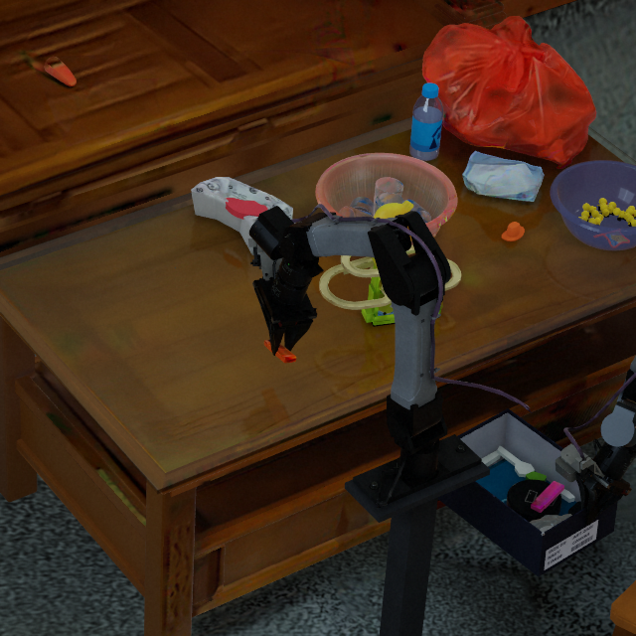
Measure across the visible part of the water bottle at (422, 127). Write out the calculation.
True span ≈ 5.7 cm
Edge pixels: (411, 127), (441, 129)
Span in pixels = √((441 - 411)² + (129 - 127)²) = 30 px
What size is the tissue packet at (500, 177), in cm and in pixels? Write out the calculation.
True span ≈ 14.7 cm
Edge pixels: (465, 170), (540, 186)
Span in pixels = √((540 - 465)² + (186 - 170)²) = 77 px
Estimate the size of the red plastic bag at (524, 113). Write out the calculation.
True span ≈ 36.4 cm
Edge pixels: (439, 30), (572, 159)
Span in pixels = √((572 - 439)² + (159 - 30)²) = 185 px
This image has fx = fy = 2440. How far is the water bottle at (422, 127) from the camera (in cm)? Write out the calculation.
Depth = focal length · true span / span in pixels = 2440 · 5.7 / 30 = 463.6 cm
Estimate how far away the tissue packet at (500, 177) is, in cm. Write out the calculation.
Depth = focal length · true span / span in pixels = 2440 · 14.7 / 77 = 465.8 cm
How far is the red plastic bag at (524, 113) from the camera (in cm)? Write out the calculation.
Depth = focal length · true span / span in pixels = 2440 · 36.4 / 185 = 480.1 cm
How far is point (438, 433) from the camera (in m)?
3.951
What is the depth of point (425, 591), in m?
4.141
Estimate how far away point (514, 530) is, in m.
4.117
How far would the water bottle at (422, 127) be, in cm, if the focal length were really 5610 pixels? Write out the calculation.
Depth = focal length · true span / span in pixels = 5610 · 5.7 / 30 = 1065.9 cm
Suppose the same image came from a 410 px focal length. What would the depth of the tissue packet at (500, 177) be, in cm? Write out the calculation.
Depth = focal length · true span / span in pixels = 410 · 14.7 / 77 = 78.3 cm
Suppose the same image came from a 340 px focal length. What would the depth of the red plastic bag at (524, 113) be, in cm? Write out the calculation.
Depth = focal length · true span / span in pixels = 340 · 36.4 / 185 = 66.9 cm
